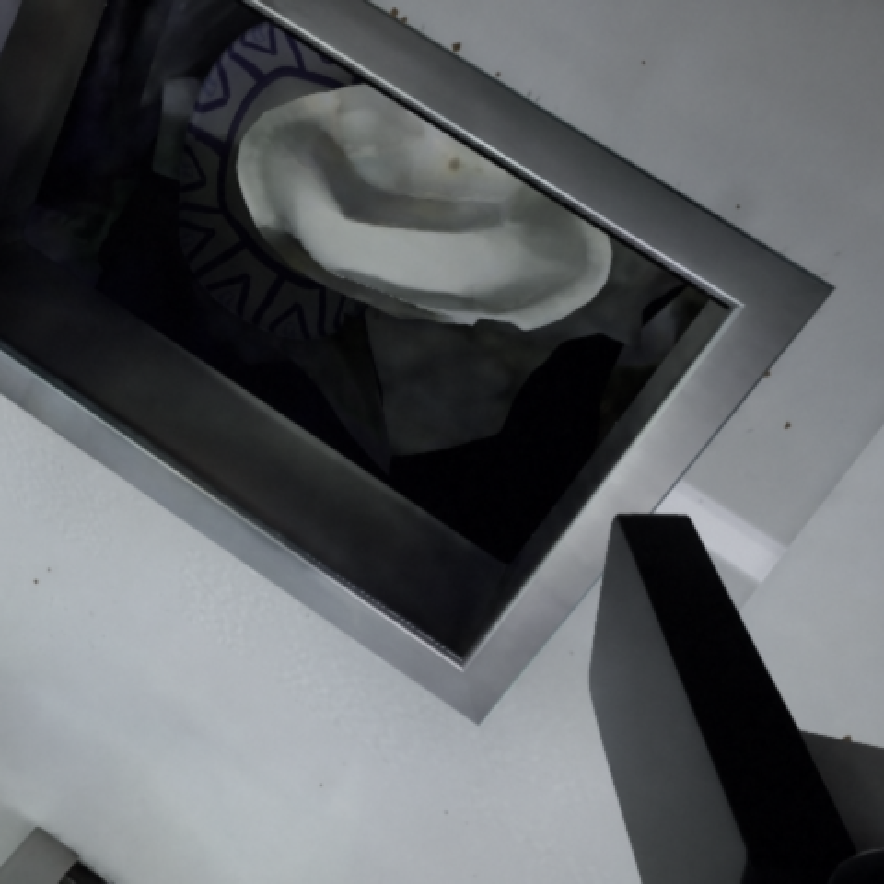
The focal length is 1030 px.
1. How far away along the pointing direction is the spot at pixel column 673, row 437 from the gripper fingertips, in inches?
Approximately 7.3 inches.
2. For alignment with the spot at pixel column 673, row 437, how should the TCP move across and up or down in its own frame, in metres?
Go 0.100 metres to the right and 0.089 metres down.
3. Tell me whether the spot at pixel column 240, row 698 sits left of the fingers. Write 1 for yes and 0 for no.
1
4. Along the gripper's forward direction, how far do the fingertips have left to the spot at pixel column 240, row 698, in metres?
Still 0.217 metres.
